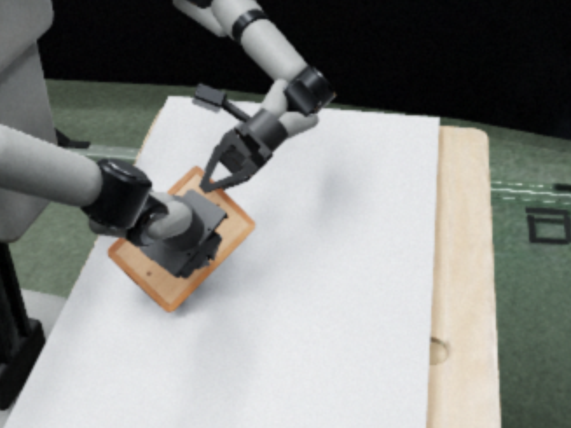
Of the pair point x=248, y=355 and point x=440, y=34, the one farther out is point x=440, y=34.
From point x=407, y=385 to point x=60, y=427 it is 0.4 m.
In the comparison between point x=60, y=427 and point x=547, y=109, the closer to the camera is point x=60, y=427.
